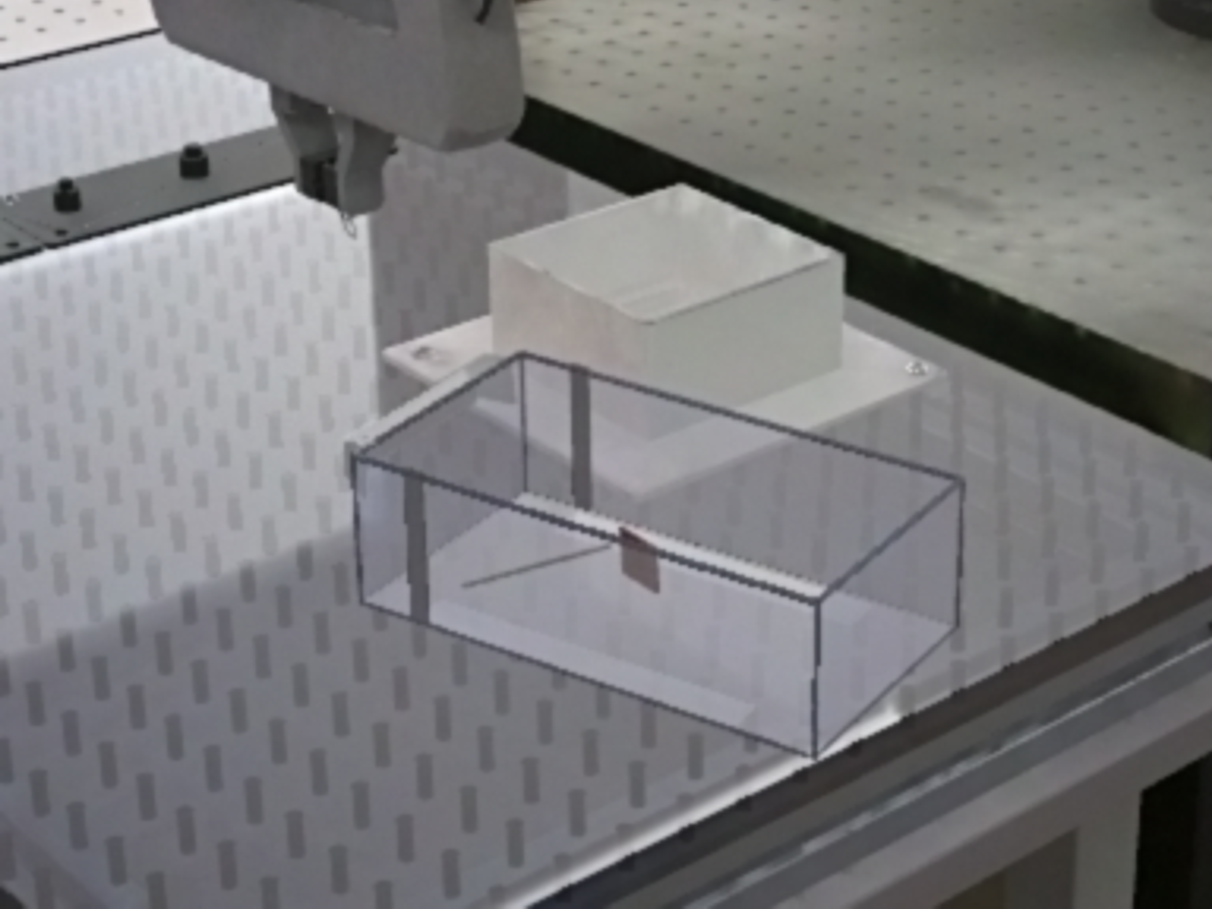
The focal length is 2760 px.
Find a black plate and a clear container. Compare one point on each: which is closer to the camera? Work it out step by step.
Black plate: at (162, 181), depth ~ 136.9 cm
Clear container: at (774, 541), depth ~ 102.0 cm
Depths: 102.0 < 136.9
Closer: clear container
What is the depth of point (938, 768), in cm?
98.5
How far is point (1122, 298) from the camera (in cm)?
122.6
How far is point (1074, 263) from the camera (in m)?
1.262
